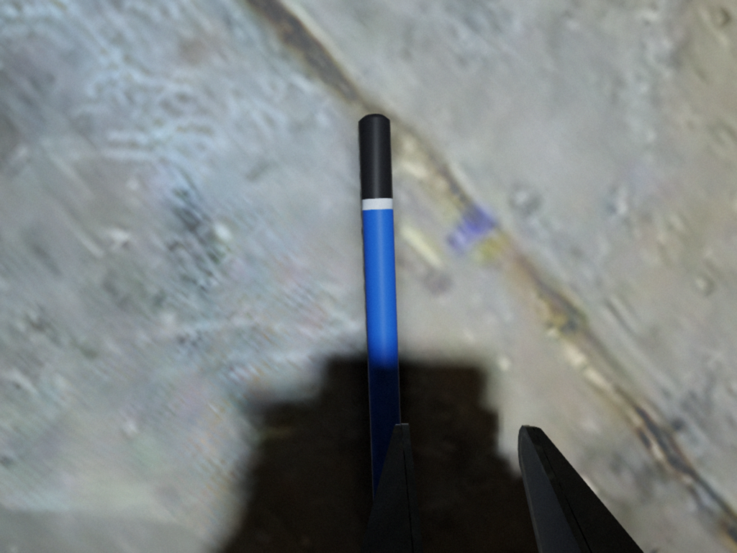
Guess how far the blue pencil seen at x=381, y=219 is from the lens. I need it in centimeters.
13.3 centimeters.
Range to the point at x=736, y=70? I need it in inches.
5.4 inches.
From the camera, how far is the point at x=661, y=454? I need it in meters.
0.144 meters.
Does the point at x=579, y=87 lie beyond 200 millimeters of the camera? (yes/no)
No.
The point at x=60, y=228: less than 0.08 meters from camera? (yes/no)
No.
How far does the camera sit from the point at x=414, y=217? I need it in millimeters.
141 millimeters.
